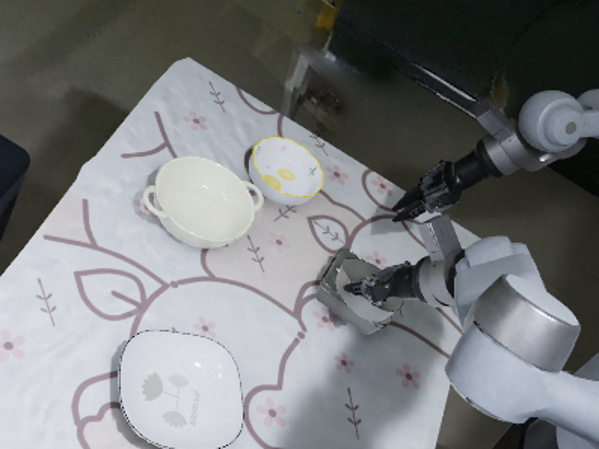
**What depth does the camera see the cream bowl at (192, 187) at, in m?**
I'd estimate 1.55m.

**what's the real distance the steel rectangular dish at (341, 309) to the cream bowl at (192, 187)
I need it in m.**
approx 0.33m

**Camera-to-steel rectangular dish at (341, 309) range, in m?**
Estimated at 1.51m.

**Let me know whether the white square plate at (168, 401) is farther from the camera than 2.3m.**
No.

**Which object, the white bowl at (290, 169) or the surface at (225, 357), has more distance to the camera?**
The white bowl at (290, 169) is the more distant one.

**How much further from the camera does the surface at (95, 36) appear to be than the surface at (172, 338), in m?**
1.52m.

